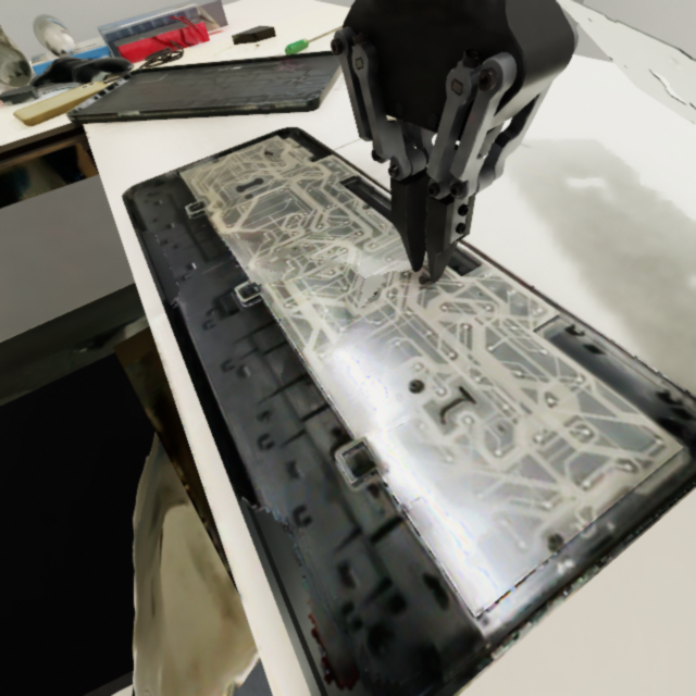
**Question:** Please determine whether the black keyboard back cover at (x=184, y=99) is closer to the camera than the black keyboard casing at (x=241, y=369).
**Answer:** no

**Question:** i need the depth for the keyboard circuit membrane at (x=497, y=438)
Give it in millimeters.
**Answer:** roughly 169 mm

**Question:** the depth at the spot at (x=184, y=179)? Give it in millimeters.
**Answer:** roughly 371 mm

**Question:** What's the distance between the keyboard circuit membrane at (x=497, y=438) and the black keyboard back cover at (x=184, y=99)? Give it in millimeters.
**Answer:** roughly 646 mm

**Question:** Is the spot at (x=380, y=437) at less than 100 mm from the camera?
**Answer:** no

